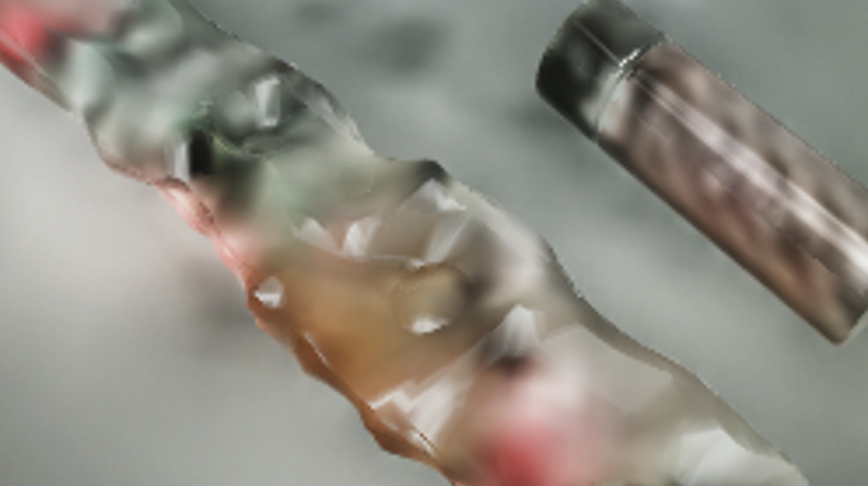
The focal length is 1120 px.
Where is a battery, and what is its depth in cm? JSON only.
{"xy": [589, 71], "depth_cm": 13.5}
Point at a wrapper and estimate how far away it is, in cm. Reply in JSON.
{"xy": [537, 449], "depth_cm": 10.9}
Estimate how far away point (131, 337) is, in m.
0.120
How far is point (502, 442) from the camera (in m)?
0.109
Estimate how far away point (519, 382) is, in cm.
11.4
